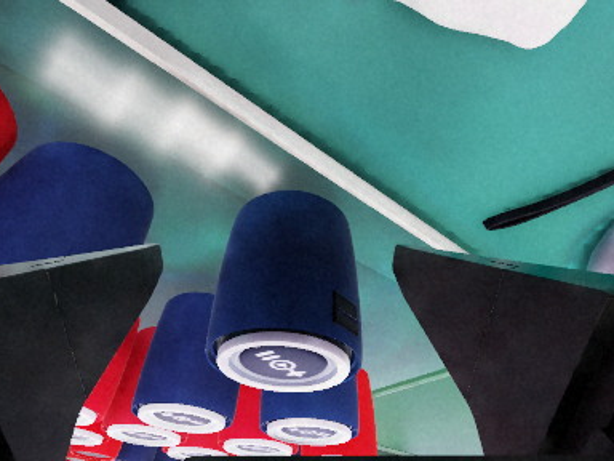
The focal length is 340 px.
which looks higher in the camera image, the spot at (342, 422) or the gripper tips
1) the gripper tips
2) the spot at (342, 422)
1)
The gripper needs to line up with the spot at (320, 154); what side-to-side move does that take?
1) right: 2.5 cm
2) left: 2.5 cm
1)
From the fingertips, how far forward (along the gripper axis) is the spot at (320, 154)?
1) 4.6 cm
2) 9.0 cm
2)
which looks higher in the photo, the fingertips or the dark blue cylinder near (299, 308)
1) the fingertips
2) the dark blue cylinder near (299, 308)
1)
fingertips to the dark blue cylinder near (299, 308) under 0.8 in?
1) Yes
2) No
2)
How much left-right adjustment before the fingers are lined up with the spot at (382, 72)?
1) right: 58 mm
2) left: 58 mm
1)
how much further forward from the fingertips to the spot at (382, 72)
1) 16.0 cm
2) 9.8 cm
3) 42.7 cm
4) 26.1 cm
2)
